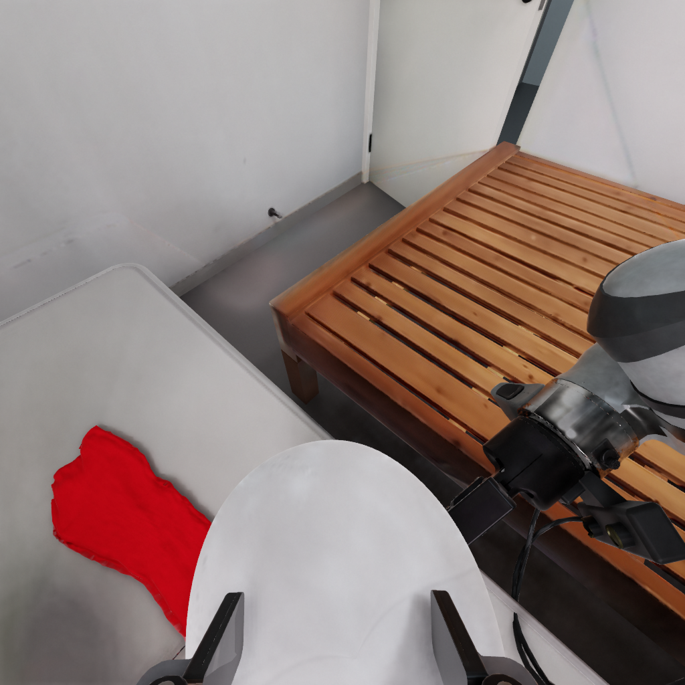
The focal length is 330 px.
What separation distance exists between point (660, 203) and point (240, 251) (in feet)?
5.769

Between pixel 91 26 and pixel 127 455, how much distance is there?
117.8 cm

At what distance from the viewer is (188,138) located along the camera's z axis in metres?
1.222

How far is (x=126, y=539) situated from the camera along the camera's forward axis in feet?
1.206

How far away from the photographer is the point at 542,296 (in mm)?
896

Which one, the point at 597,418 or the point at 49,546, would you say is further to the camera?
the point at 49,546

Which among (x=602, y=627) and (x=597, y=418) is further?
(x=602, y=627)

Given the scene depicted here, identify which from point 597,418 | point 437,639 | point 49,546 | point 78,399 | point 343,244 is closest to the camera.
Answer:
point 437,639

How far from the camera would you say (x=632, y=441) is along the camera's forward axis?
11.00 inches

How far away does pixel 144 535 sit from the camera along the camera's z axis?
36.7 centimetres

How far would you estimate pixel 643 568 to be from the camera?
0.533m

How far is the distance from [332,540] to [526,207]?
4.366 feet

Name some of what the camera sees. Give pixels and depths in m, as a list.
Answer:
- red scarf (136,506): 0.385 m

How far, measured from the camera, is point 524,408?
0.322 metres

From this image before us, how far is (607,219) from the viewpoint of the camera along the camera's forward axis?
43.83 inches

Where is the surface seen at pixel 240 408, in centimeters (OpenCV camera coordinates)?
(-14.8, 9.6, 47.5)

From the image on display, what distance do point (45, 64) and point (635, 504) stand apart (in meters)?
1.459

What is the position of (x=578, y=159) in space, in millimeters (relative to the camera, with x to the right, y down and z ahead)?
(1002, -775, 1382)
